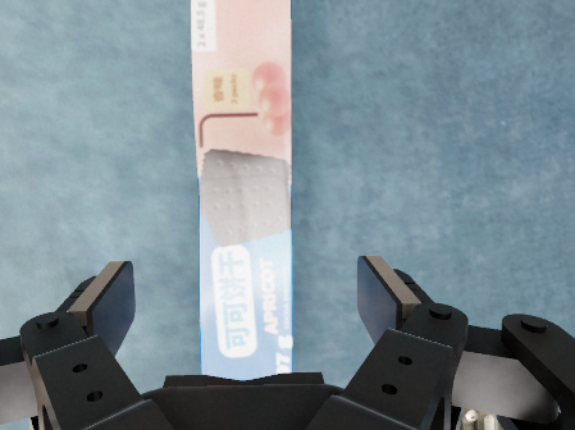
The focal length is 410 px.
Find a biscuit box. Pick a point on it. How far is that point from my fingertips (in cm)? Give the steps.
Where the fingertips would meet: at (245, 280), depth ≈ 14.8 cm
Biscuit box: at (229, 78), depth ≈ 20.5 cm
Forward = object depth - fingertip depth = 20.5 - 14.8 = 5.7 cm
Right of the fingertips ≈ -0.8 cm
Down from the fingertips ≈ -8.3 cm
Total distance = sqrt(forward^2 + right^2 + down^2) = sqrt(5.7^2 + (-0.8)^2 + (-8.3)^2) = 10.1 cm
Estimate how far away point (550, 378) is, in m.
0.078
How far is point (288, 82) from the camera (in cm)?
20.6
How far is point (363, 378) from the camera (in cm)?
7.0
